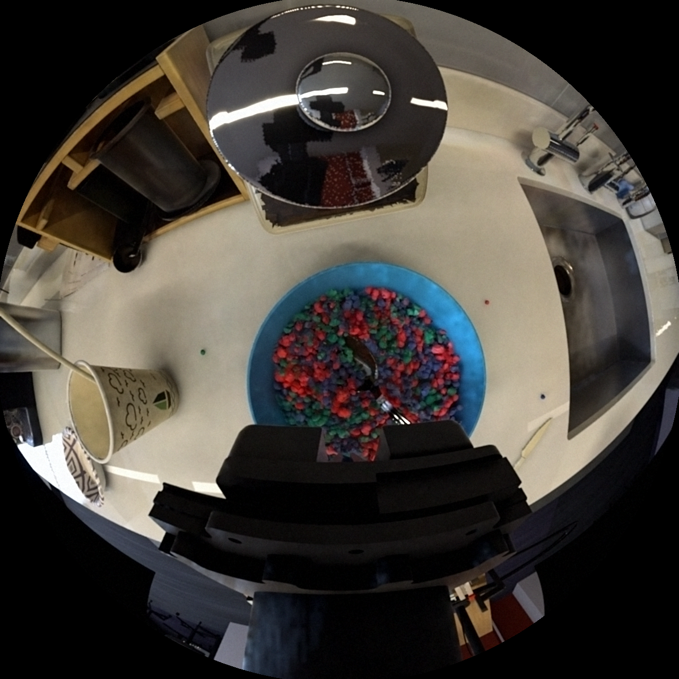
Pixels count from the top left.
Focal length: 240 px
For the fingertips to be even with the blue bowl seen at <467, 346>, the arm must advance 4 cm.
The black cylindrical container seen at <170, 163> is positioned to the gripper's left.
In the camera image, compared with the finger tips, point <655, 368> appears higher.
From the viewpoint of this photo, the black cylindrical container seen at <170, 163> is 13 cm away.
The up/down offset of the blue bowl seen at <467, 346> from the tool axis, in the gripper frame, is 6 cm up.
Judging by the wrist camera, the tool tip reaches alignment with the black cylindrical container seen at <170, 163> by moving up.
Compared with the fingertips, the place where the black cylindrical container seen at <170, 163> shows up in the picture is higher.
